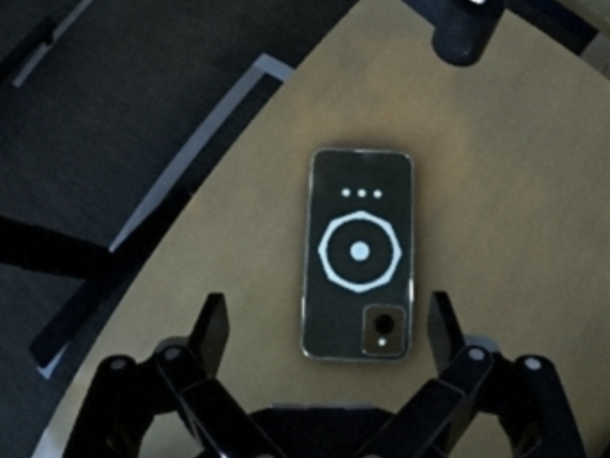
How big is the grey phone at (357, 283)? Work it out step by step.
Actual span ~ 14.7 cm
Opposite edges: (355, 361), (363, 150)
Span in the image = sqrt((363 - 355)**2 + (361 - 150)**2) = 211 px
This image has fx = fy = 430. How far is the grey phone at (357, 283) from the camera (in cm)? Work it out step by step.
Distance = focal length * actual span / span in the image = 430 * 14.7 / 211 = 30.0 cm
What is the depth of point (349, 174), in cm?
30.1
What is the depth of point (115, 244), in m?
1.045
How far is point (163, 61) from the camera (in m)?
1.133
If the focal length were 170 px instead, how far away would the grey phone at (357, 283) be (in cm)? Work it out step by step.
Distance = focal length * actual span / span in the image = 170 * 14.7 / 211 = 11.8 cm
